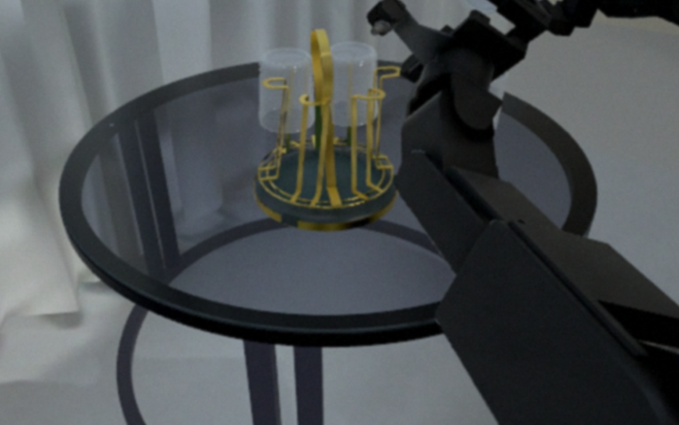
The camera sees point column 378, row 339 at a depth of 24.3 inches.
The distance from the camera to point column 339, row 339 is 24.1 inches.
In camera coordinates, the gold cup rack located at column 325, row 140 has a depth of 27.8 inches.
